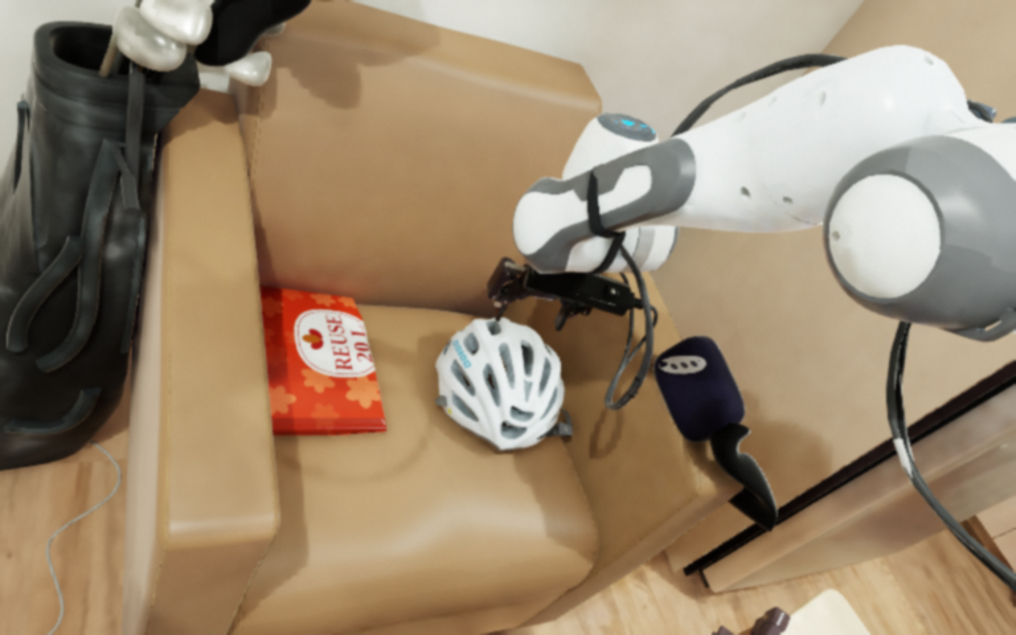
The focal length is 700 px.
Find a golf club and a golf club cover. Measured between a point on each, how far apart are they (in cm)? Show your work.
Golf club: pixel (154, 49), depth ≈ 78.7 cm
Golf club cover: pixel (684, 365), depth ≈ 100.1 cm
Gap across the image ≈ 74.5 cm
Depth gap = 100.1 - 78.7 = 21.4 cm
Total distance = √(gap across the image² + depth gap²) = √(74.5² + 21.4²) = 77.5 cm
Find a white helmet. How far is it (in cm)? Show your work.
Location: (524, 376)
Opposite edges: (486, 320), (510, 449)
Span in pixels = √((510 - 486)² + (449 - 320)²) = 131 px
Physical span ≈ 21.6 cm
Depth = focal length · physical span / span in pixels = 700 · 21.6 / 131 = 115.4 cm
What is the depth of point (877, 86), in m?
0.441
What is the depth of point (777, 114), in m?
0.502
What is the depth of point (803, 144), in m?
0.481
